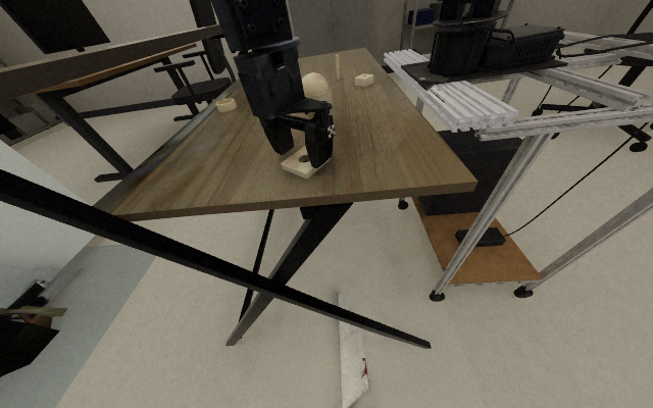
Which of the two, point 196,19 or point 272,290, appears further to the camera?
point 196,19

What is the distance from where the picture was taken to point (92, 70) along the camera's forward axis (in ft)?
0.70

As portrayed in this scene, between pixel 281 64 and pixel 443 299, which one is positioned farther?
pixel 443 299

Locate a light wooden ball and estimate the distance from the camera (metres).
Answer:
(312, 86), 0.254 metres

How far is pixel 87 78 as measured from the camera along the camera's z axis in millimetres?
1219

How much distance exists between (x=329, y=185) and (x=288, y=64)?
0.11m

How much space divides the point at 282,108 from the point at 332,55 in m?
0.72

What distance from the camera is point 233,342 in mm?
710

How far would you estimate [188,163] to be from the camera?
294mm

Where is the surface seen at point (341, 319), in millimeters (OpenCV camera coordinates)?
(33, 256, 443)

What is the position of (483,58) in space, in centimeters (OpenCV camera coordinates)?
(28.5, -26.5, 36.6)

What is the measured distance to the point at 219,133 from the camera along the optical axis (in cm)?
36.0

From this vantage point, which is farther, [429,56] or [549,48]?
[429,56]

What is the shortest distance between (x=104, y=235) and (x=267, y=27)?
27.1 centimetres

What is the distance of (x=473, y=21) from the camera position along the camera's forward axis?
31.8 centimetres

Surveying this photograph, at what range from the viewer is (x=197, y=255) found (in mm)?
273

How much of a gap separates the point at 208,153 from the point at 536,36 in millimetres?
577

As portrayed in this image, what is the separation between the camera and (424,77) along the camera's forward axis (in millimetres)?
396
